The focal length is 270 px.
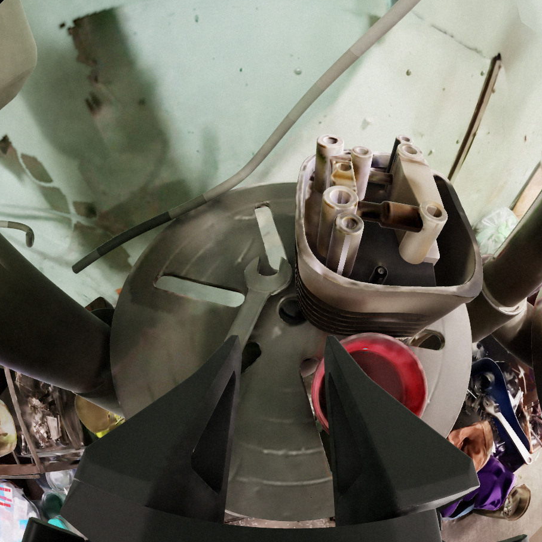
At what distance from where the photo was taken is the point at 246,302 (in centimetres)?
18.1

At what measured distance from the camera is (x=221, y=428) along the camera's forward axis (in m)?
0.086

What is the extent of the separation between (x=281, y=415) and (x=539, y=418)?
2.921ft

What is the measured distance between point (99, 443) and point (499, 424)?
0.790 meters

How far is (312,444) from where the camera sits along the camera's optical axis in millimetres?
132

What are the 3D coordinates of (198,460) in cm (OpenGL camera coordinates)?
(-2.7, -6.8, -7.8)

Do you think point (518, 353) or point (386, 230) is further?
point (518, 353)

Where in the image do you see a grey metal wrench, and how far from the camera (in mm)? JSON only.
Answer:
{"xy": [262, 284], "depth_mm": 187}

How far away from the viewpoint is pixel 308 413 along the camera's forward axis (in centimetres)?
14.3

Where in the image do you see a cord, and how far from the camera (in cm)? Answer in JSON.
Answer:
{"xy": [407, 0], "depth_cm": 7.8}

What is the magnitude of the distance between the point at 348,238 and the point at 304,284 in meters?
0.048

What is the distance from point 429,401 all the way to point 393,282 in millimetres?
88

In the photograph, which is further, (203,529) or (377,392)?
(377,392)

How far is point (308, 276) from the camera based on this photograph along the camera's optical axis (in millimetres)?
135

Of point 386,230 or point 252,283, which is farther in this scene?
point 252,283

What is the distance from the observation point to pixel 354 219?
0.108 m

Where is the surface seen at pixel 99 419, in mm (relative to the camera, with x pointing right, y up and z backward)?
(-411, -350, -480)

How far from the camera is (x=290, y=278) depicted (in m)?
0.186

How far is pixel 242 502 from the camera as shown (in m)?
0.114
